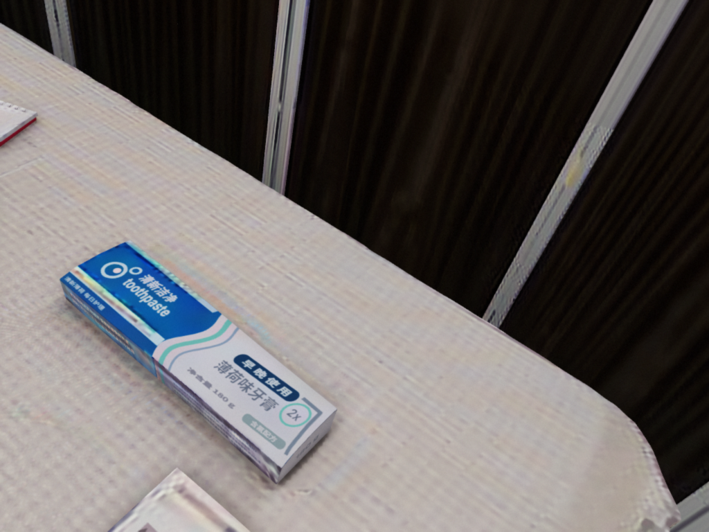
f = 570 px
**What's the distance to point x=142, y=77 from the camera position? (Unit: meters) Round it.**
1.21 m

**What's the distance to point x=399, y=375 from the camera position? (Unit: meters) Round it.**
0.47 m

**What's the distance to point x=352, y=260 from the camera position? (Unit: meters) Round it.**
0.56 m

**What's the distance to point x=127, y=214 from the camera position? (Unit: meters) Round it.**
0.54 m

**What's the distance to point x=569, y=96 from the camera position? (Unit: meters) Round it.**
0.98 m

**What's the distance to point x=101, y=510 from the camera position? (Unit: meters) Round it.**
0.36 m

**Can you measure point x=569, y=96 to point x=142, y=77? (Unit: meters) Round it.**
0.85 m

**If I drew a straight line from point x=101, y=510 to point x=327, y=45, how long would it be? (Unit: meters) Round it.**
0.85 m

